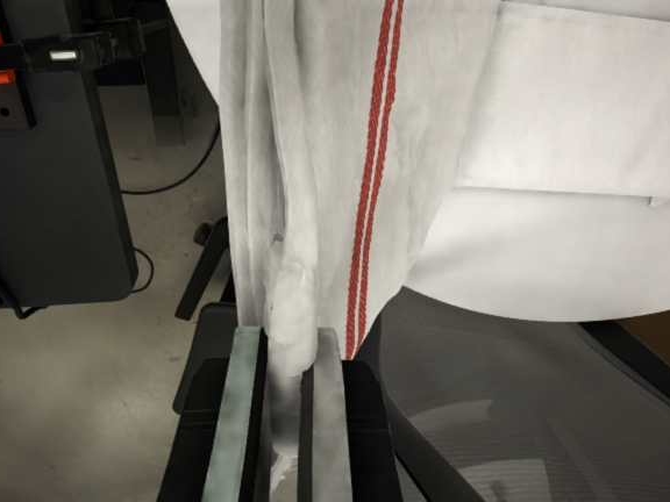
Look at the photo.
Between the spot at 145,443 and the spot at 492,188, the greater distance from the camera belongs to the spot at 145,443.
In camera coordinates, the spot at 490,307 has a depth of 493 mm.
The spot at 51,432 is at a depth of 1477 mm.
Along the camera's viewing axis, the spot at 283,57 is 75 mm out.
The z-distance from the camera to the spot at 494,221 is 437 mm.
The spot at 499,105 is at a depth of 373 mm.
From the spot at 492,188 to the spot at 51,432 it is 1698 mm.
